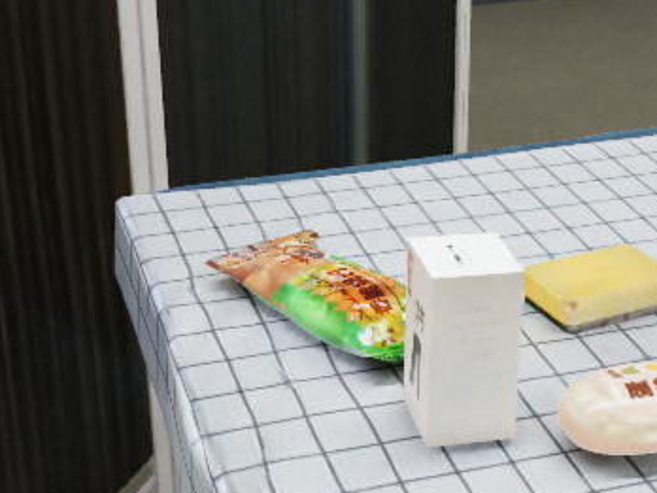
From the yellow sponge at (x=623, y=289), how far is the white carton box at (x=450, y=344)?
A: 9 inches B: 16 inches
Answer:
A
What's the z-distance of the white carton box at (x=450, y=344) from the camera?
A: 60 inches B: 175 inches C: 35 inches D: 103 inches
Answer:
C
From this vantage point, how far off is the point at (x=174, y=269)?
A: 47 inches B: 75 inches
Answer:
A
please estimate depth for the point at (x=384, y=261)
A: 28 inches B: 78 inches C: 47 inches
Answer:
C
What distance is there between the point at (x=112, y=106) and the point at (x=174, y=269)?
A: 10 inches B: 21 inches
Answer:
B
What is the distance between the camera and the yellow sponge at (x=623, y=289)?
A: 76 inches B: 42 inches
Answer:
B
